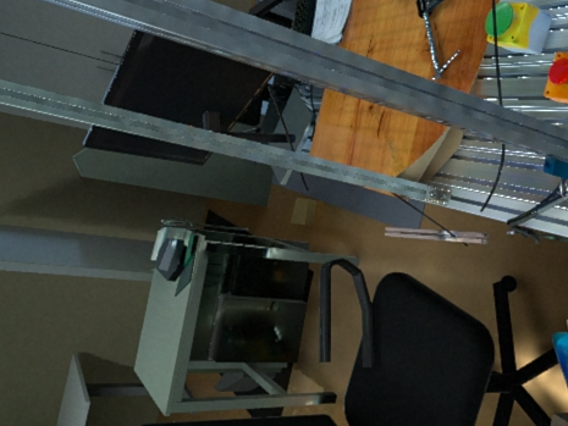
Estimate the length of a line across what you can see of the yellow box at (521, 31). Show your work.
Physical span ≈ 8.7 cm
Edges: (519, 52), (525, 2)
Apparent span = √((525 - 519)² + (52 - 2)²) = 50 px
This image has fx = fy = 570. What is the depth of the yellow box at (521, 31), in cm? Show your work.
Distance from the camera = focal length × physical span / apparent span = 570 × 8.7 / 50 = 99.2 cm
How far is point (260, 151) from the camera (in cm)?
92.3
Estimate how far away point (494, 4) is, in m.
0.722
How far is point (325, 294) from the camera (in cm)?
154.0
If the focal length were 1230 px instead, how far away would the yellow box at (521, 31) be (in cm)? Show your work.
Distance from the camera = focal length × physical span / apparent span = 1230 × 8.7 / 50 = 214.0 cm
